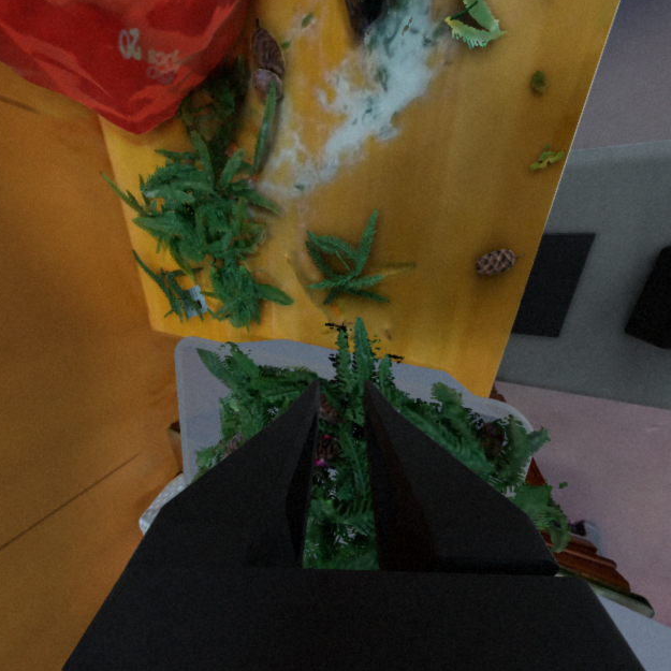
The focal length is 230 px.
Is the bushy green branch @ x=243, y=278 or the green branches @ x=490, y=446 the nearer one?
Answer: green branches
Is the brown pine cone @ x=268, y=47 or pixel x=529, y=612 the nearer one?
Answer: pixel x=529, y=612
Is pixel x=209, y=89 or pixel x=607, y=310 the nearer one?
Answer: pixel x=209, y=89
Is pixel x=230, y=206 or pixel x=607, y=186 the nearer one?
Answer: pixel x=230, y=206
Is pixel x=263, y=383 or pixel x=581, y=554 the nearer one?
Answer: pixel x=263, y=383
dist pixel x=209, y=89 to the green branches @ x=490, y=446? (in millimeters)
Answer: 403
how far apart the brown pine cone @ x=268, y=47 and the bushy green branch @ x=243, y=278
(in millimeters)
Answer: 232
Can you estimate how far pixel x=581, y=554 is from pixel x=607, y=186? (in millimeters)
Answer: 557
